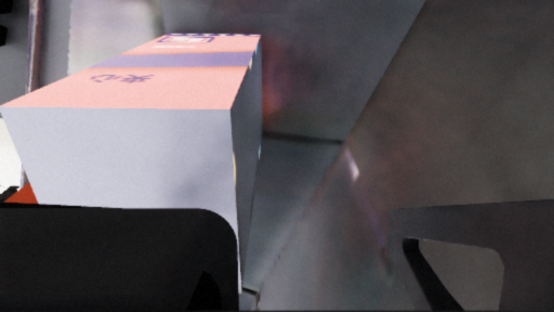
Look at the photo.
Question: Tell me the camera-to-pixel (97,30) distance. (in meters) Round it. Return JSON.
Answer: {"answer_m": 0.30}

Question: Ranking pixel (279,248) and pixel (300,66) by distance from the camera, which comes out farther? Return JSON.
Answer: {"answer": "pixel (279,248)"}

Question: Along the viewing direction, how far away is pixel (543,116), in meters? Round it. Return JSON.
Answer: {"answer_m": 0.14}

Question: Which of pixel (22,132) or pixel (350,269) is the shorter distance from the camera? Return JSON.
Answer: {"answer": "pixel (22,132)"}

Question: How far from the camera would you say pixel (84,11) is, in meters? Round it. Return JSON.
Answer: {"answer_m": 0.29}

